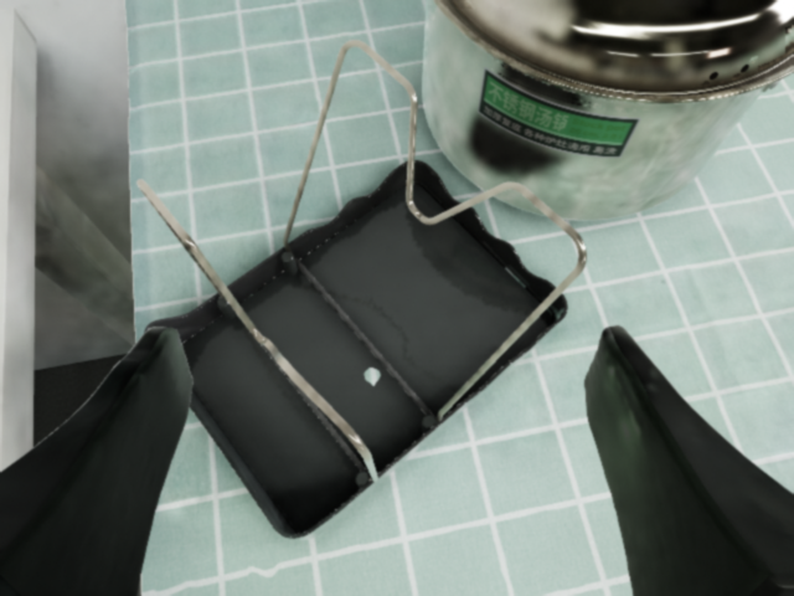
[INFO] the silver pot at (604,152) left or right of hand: Right.
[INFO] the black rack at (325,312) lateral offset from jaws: 4.0 centimeters left.
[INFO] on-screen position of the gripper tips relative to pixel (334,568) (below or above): Above.
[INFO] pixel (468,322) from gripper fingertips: 21.2 centimeters.
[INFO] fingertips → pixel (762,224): 34.1 centimeters.
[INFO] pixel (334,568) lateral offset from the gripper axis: 2.9 centimeters left.
